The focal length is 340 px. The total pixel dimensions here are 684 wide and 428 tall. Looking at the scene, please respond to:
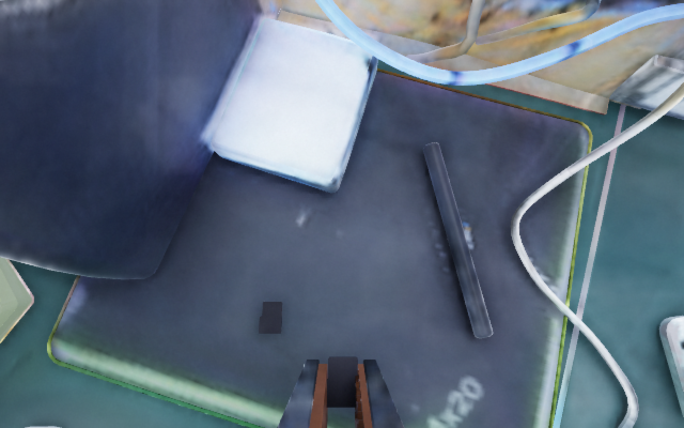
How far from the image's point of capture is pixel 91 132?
110 mm

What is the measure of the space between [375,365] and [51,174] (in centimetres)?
11.6

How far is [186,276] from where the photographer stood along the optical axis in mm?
173

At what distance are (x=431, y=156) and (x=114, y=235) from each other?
0.148 m

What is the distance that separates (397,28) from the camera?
0.197 m

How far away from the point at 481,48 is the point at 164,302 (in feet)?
0.713

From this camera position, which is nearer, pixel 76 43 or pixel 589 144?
pixel 76 43

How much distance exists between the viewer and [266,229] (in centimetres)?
17.8

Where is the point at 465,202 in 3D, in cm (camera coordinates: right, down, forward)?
(6.5, -0.6, 18.1)

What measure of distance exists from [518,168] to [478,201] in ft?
0.098

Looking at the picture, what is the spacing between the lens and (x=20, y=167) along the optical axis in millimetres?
92

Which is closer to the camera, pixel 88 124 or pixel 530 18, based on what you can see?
pixel 88 124

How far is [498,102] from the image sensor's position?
19.2cm

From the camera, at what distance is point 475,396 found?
162mm

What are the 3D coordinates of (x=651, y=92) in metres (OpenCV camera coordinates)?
(0.162, -0.064, 0.179)

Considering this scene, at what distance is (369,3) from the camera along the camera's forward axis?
188 millimetres

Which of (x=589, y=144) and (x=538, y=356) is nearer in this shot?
(x=538, y=356)
